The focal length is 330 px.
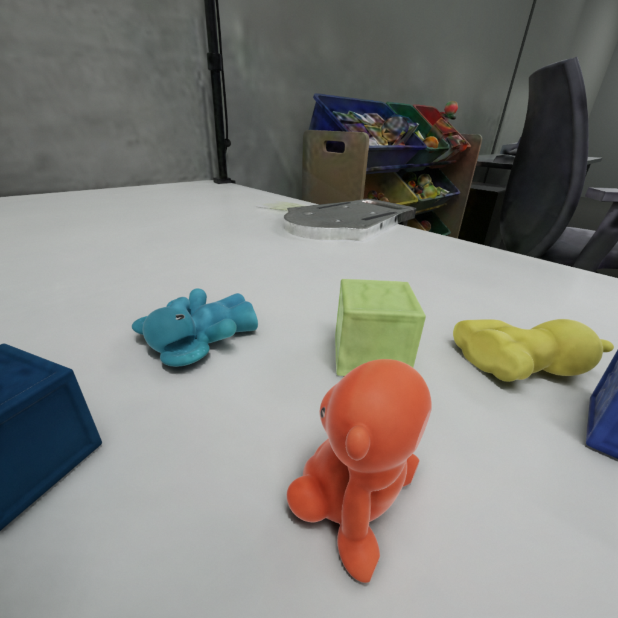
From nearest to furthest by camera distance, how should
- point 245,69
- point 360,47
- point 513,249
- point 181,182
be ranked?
point 181,182
point 245,69
point 513,249
point 360,47

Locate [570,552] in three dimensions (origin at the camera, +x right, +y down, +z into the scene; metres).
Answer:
(0.114, 0.107, 0.146)

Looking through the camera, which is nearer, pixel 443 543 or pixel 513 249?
pixel 443 543

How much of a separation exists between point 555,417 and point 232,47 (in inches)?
51.21

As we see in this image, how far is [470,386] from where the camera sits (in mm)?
239

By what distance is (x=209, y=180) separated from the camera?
1058mm

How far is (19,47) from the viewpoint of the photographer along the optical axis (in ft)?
2.245

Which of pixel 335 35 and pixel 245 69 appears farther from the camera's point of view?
pixel 335 35

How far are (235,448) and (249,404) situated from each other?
34 millimetres

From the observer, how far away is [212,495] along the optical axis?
6.46 inches

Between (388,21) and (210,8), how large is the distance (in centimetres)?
104.1

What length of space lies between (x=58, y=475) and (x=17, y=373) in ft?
0.179

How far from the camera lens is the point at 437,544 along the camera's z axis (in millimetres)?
147

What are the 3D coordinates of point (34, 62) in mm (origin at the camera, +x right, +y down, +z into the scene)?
(-582, -523, 707)

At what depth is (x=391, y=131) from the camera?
3.900ft

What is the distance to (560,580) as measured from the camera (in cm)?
13.7

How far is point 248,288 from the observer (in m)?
0.371
